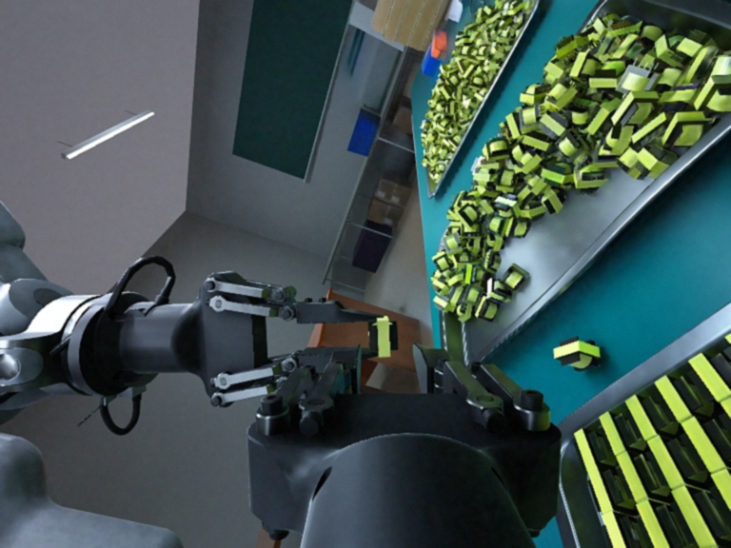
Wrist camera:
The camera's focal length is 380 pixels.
The Euclidean distance from the steel tray @ x=485, y=101 to the loose component @ x=528, y=113 measures 35.1 cm.
Checking the steel tray @ x=485, y=101 against point x=454, y=464, the one with less depth is point x=454, y=464.
Measured point to point, point x=0, y=475 and point x=453, y=300 are 48.1 cm apart.
